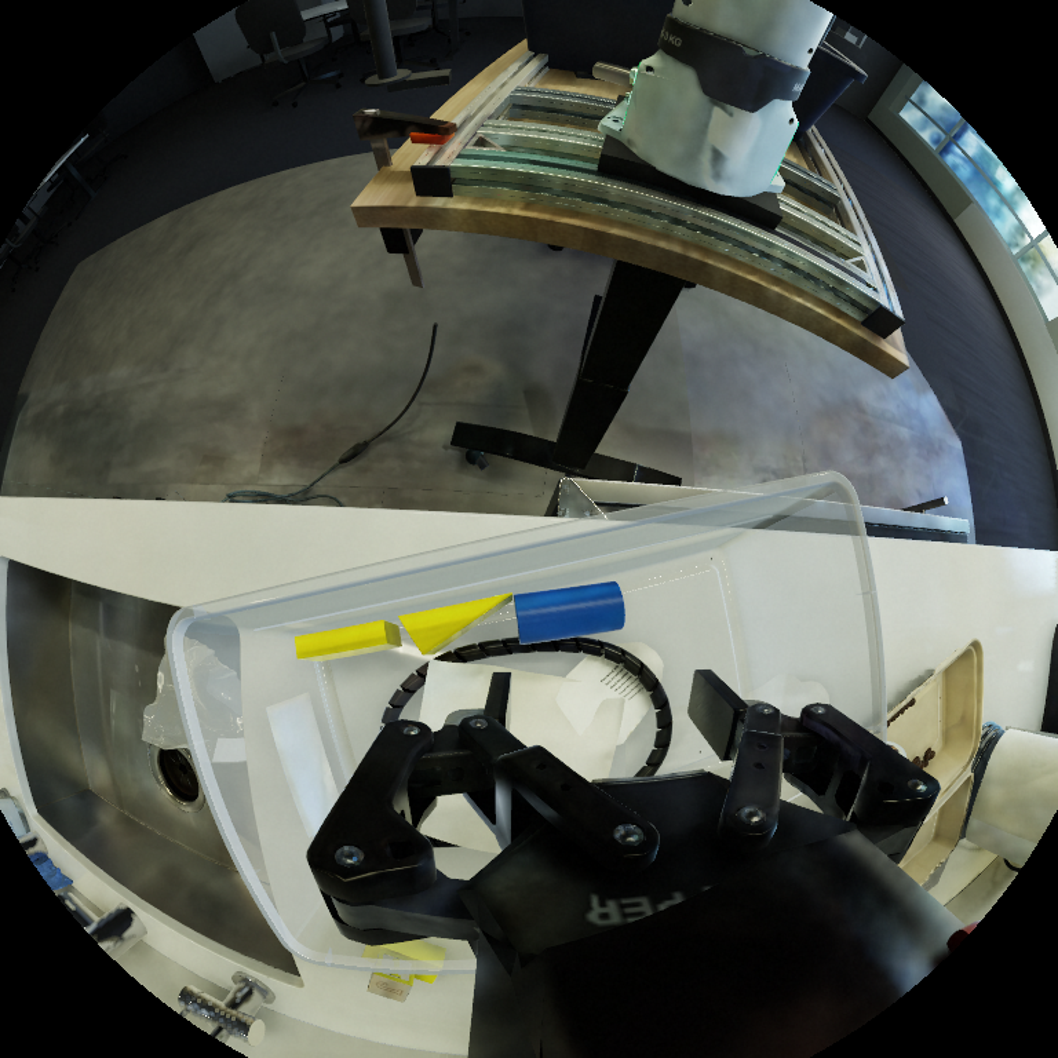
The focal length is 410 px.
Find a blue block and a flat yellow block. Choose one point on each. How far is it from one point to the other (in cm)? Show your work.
Blue block: pixel (573, 602), depth ~ 22.1 cm
Flat yellow block: pixel (385, 630), depth ~ 21.3 cm
Offset in the image plane ~ 10.5 cm
Depth offset = 22.1 - 21.3 = 0.8 cm
Distance = sqrt(offset in the image plane**2 + depth offset**2) = sqrt(10.5**2 + 0.8**2) = 10.5 cm
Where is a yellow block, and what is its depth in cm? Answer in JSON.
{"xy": [451, 626], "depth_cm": 21.5}
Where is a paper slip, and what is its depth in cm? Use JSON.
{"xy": [573, 703], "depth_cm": 23.6}
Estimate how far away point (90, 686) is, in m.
0.356
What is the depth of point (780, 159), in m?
0.208
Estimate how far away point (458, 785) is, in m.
0.099
